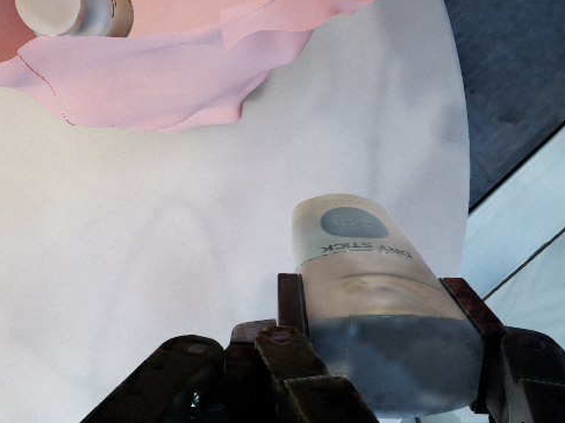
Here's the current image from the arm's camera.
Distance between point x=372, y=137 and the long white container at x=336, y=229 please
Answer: I get 25.9 centimeters.
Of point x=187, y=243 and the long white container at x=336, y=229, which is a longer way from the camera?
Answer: Point x=187, y=243 is further.
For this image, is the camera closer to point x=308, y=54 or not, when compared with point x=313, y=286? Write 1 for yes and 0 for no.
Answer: 0
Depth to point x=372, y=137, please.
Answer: 43.9 centimeters.
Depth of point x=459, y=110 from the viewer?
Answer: Somewhere near 43.4 centimeters.
